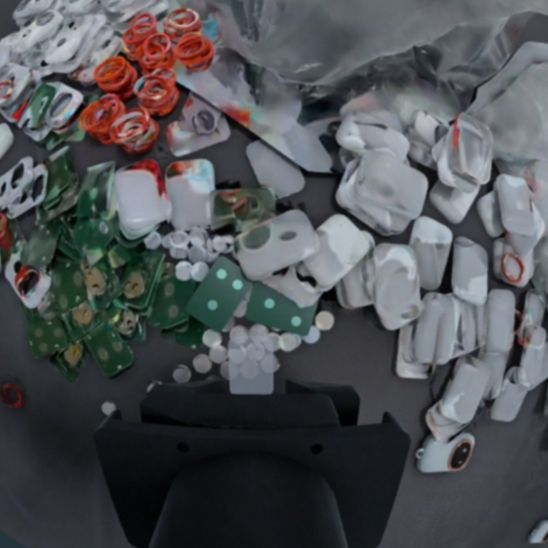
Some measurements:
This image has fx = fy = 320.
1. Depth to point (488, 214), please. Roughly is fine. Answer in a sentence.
I'd estimate 23 centimeters.
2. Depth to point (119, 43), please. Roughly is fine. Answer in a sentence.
I'd estimate 21 centimeters.
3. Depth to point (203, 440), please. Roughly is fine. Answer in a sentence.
I'd estimate 8 centimeters.
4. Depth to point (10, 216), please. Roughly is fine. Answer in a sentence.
I'd estimate 21 centimeters.
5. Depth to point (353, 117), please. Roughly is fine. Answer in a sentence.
I'd estimate 21 centimeters.
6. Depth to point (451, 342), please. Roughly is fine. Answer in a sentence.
I'd estimate 21 centimeters.
